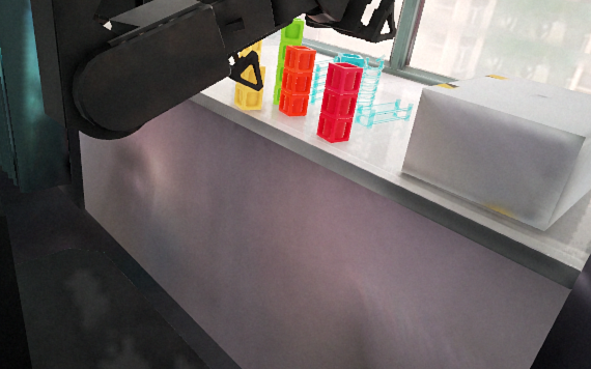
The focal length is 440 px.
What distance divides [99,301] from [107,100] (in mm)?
691

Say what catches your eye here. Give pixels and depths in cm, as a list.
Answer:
- red cube (330, 129): 79.5 cm
- white box (547, 135): 56.1 cm
- orange-red cube (307, 57): 86.4 cm

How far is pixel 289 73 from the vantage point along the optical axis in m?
0.875

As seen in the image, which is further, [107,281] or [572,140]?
[107,281]

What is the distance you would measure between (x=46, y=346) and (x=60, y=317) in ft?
0.254

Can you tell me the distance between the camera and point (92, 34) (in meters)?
0.400

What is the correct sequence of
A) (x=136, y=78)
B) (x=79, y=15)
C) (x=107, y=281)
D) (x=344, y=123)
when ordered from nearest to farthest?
1. (x=79, y=15)
2. (x=136, y=78)
3. (x=344, y=123)
4. (x=107, y=281)

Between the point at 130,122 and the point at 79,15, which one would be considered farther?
the point at 130,122

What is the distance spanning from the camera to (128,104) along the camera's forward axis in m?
0.425

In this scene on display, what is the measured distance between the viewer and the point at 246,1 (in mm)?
519

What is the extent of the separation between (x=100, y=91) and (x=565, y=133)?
0.527 meters

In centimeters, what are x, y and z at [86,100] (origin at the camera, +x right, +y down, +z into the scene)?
(-18.9, -7.7, 39.6)

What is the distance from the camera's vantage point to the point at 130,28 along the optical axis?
0.445m

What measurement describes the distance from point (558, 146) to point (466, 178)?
0.421 ft

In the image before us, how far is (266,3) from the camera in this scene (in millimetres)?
542

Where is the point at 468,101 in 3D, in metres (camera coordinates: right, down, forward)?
(0.239, -0.116, 0.622)

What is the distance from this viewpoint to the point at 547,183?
0.578m

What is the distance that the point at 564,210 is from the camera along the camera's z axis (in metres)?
0.654
